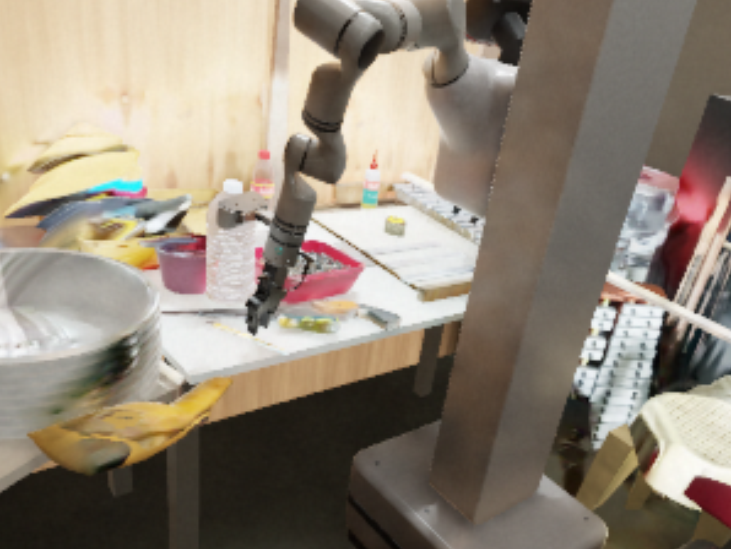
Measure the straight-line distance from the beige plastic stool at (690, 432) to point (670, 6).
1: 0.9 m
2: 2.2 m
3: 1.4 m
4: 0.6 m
1: 0.9 m
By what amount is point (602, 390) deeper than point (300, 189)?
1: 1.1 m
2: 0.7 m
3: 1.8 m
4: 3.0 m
1: 1.1 m
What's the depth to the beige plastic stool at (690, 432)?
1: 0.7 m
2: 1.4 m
2: 1.4 m
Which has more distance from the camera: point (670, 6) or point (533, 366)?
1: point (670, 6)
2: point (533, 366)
2: point (533, 366)
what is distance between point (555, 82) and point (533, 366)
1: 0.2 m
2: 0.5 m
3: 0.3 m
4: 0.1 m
2: 0.5 m
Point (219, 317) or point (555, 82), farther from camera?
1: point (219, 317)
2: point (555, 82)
1: point (219, 317)
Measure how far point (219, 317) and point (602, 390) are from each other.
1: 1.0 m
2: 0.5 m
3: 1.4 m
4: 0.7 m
3: 1.4 m
